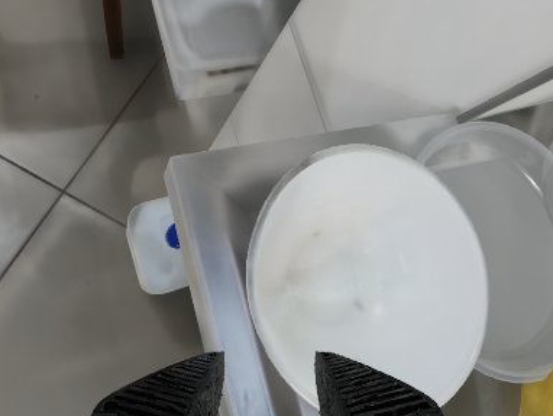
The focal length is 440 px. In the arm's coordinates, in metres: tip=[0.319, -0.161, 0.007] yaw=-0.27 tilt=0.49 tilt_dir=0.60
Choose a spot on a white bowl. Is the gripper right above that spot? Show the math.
White bowl: at (340, 218)
Spot straight below the gripper: (220, 340)
Offset right in the image ≈ 0.073 m
Offset up in the image ≈ 0.071 m
Image right, in the arm's axes = (cos(yaw), sin(yaw)) = (cos(-0.27), sin(-0.27)) = (0.964, -0.267)
Image up, in the arm's axes = (-sin(yaw), cos(yaw)) = (0.267, 0.964)
Move = offset right × image right + offset up × image up = 0.073 × (0.964, -0.267) + 0.071 × (0.267, 0.964) = (0.089, 0.049) m
Target = tip + move = (0.319, -0.161) + (0.089, 0.049) = (0.408, -0.112) m
Length of the move = √(0.089² + 0.049²) = 0.102 m
Lined up (within 0.02 m)? 0.102 ≥ 0.02, so no
